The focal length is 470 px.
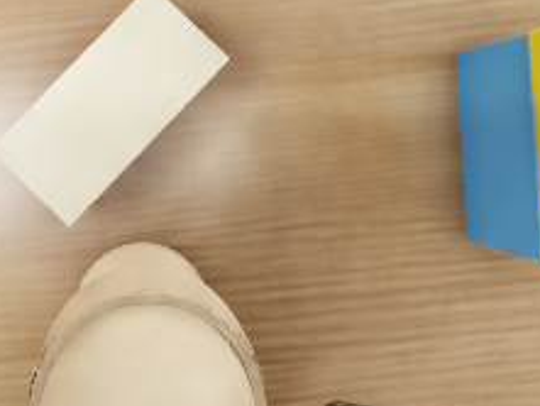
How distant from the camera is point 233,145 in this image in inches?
6.02

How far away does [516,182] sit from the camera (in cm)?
15.6

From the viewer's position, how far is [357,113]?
0.537 feet

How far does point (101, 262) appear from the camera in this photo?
141 mm

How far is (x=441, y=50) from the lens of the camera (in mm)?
170

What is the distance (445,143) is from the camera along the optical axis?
0.570 ft

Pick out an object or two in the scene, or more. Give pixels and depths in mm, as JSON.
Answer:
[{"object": "wooden cup", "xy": [138, 272], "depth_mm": 104}, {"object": "blue block", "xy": [487, 182], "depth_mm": 166}, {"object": "cream wooden block", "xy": [67, 167], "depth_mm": 112}]

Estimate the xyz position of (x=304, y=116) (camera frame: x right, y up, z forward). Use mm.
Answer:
(8, 30, 159)

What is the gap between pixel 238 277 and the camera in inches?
6.25

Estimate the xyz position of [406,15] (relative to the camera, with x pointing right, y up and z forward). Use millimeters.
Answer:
(41, 65, 165)

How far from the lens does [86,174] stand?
113 mm
